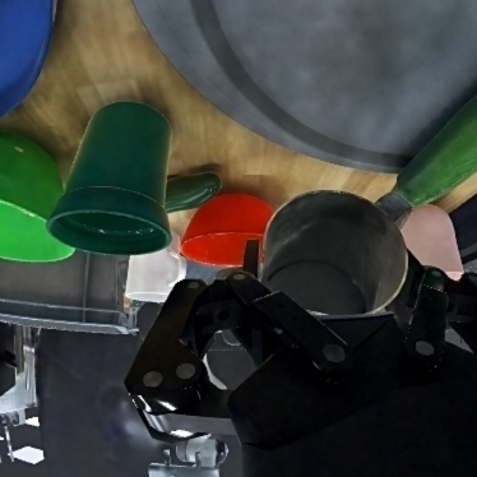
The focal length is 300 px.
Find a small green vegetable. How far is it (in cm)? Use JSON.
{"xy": [179, 188], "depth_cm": 23.8}
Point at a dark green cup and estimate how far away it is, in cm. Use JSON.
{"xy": [120, 223], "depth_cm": 18.8}
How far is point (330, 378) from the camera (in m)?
0.07
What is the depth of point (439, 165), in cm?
19.1
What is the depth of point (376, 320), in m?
0.10
